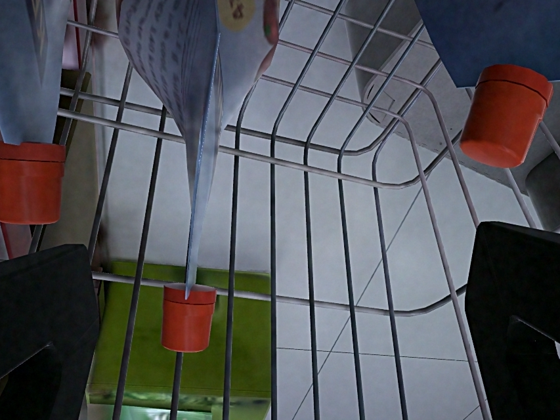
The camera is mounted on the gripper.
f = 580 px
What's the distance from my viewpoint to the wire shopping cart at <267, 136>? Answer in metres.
I'd say 0.36 meters.

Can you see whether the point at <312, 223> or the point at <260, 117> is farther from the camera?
The point at <312, 223>, it's more distant.

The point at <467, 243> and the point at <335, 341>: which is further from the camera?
The point at <335, 341> is farther.

